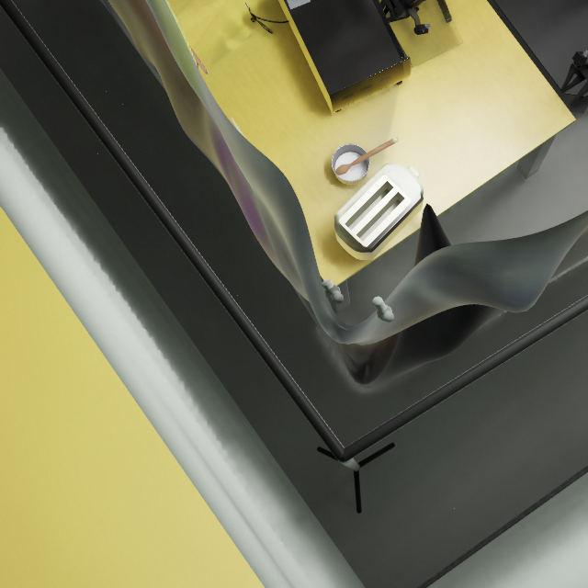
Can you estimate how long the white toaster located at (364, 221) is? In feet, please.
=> 0.9 ft
